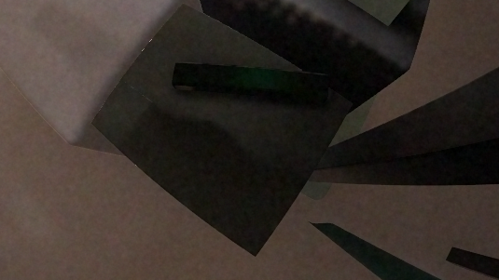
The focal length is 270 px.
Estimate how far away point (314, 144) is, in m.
0.19
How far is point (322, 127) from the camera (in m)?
0.19
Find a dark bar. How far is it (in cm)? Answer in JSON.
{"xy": [208, 75], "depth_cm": 18.6}
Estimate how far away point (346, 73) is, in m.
0.27
